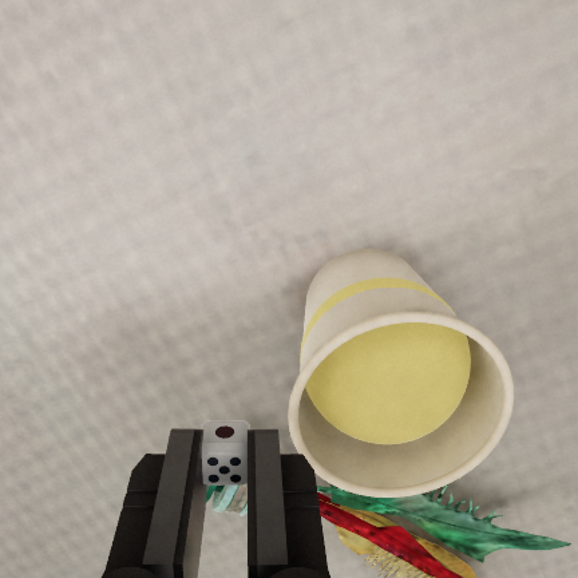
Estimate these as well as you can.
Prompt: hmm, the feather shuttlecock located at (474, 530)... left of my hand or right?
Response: Right.

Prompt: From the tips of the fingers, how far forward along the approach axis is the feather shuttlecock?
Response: 11.1 cm.

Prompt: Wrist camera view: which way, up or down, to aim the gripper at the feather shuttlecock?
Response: Down.

